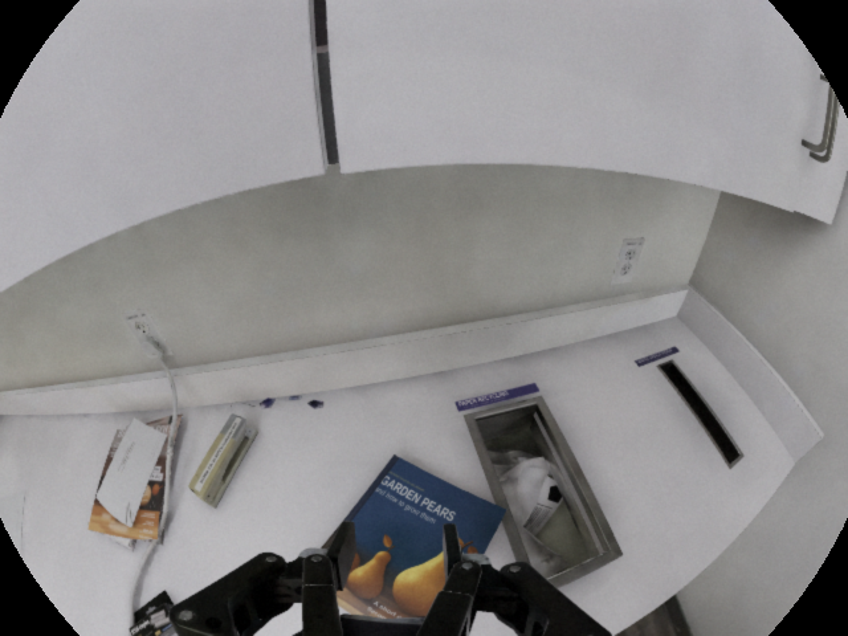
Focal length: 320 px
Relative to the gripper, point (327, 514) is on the left.
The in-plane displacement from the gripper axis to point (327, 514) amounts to 0.137 m left and 0.158 m down.
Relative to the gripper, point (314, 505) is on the left.
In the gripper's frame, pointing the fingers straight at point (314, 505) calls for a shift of 0.162 m left and 0.148 m down.
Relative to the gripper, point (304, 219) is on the left.
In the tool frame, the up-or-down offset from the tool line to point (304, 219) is 0.290 m up.
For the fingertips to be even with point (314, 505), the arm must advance 0.308 m.
